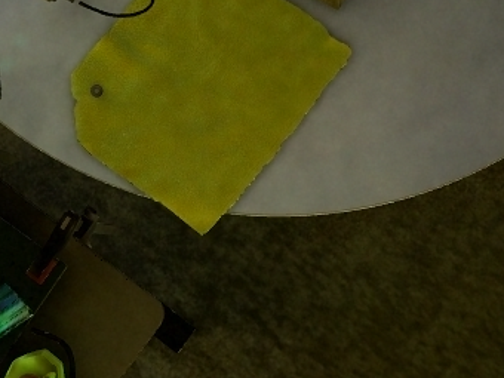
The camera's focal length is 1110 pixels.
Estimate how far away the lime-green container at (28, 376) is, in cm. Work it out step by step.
True size: about 8.1 cm
Endpoints: (6, 376), (65, 376)
Size in the image = 65 - 6 = 59 px
Distance from the camera = focal length * true size / size in the image = 1110 * 8.1 / 59 = 152.4 cm
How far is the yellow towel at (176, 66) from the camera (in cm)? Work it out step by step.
True size: about 31.8 cm
Endpoints: (116, 20), (281, 146)
Size in the image = sqrt((281 - 116)^2 + (146 - 20)^2) = 208 px
Distance from the camera = focal length * true size / size in the image = 1110 * 31.8 / 208 = 169.7 cm
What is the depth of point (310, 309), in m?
2.317
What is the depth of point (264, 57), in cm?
167.8
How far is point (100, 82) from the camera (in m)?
1.692
